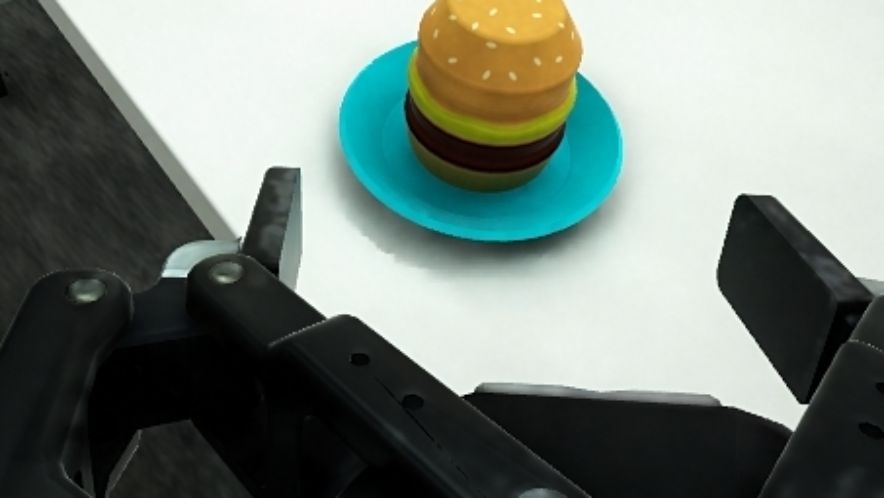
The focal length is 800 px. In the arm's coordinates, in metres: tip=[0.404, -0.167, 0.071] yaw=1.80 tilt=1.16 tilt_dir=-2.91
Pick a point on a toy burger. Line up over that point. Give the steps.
Toy burger: at (520, 43)
Going straight down, the gripper lands at: (460, 353)
Error right in the picture ≈ 0.011 m
Error up in the picture ≈ 0.061 m
Picture right, in the arm's axes = (cos(yaw), sin(yaw)) = (cos(1.80), sin(1.80)) = (-0.227, 0.974)
Picture up, in the arm's axes = (-sin(yaw), cos(yaw)) = (-0.974, -0.227)
Move = error right × picture right + error up × picture up = 0.011 × (-0.227, 0.974) + 0.061 × (-0.974, -0.227) = (-0.062, -0.003) m
New position = tip + move = (0.404, -0.167) + (-0.062, -0.003) = (0.342, -0.170) m
Distance to move = √((-0.062)² + (-0.003)²) = 0.062 m
Lined up to begin with (within 0.02 m)? 0.062 ≥ 0.02, so no
